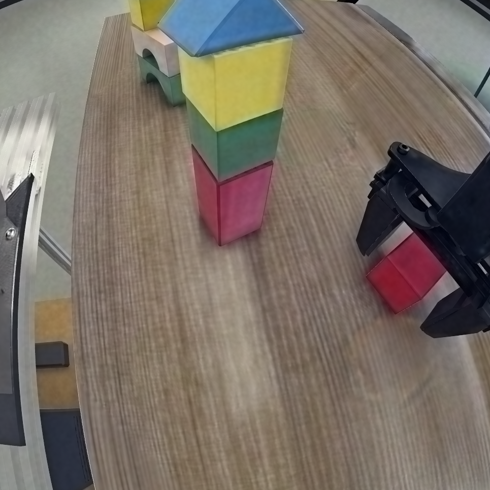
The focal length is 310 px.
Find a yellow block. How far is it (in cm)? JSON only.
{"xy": [251, 73], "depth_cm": 9.2}
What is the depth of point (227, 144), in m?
0.11
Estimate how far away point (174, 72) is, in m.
0.23
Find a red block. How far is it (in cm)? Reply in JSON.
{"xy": [240, 198], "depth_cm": 15.0}
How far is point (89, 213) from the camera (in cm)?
19.7
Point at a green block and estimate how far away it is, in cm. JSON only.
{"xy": [248, 140], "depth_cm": 11.8}
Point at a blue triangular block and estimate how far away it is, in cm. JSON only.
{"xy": [213, 25], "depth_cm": 7.4}
